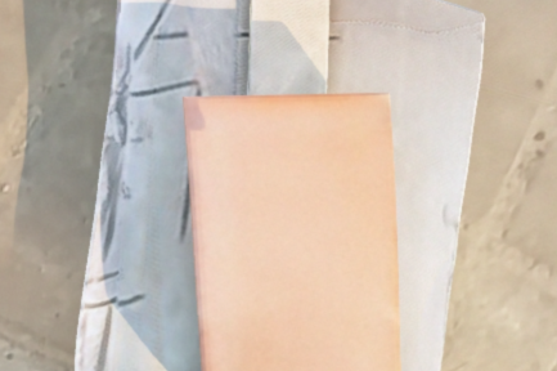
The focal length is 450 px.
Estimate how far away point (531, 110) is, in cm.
35.5
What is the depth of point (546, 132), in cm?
35.8
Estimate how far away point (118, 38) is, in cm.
22.6
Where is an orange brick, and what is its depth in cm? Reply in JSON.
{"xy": [308, 235], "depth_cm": 17.8}
